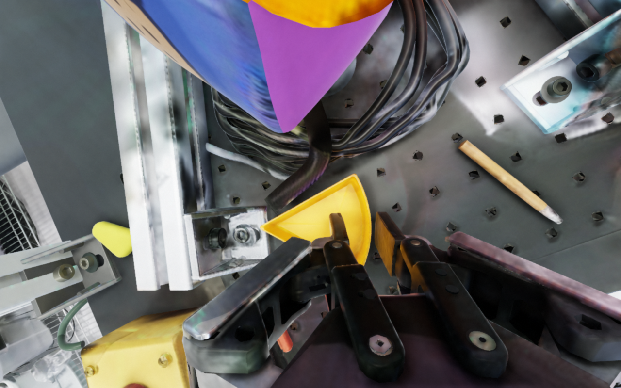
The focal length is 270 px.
By my estimate, the pencil at x=514, y=185 is 16.0 centimeters from the camera.
Measured from the camera, pixel x=219, y=213 is 17.2 centimeters away.
Seen from the camera, pixel x=14, y=141 lies at a depth of 52.5 centimeters.
By my estimate, pixel x=90, y=44 is 22.6 centimeters from the camera.
Pixel x=48, y=228 appears at a camera distance of 112.4 centimeters.
The distance between the lens and pixel x=268, y=322 is 10.4 centimeters.
The camera is separated from pixel x=197, y=211 by 17.9 centimeters.
Pixel x=614, y=88 is at a depth of 14.5 centimeters.
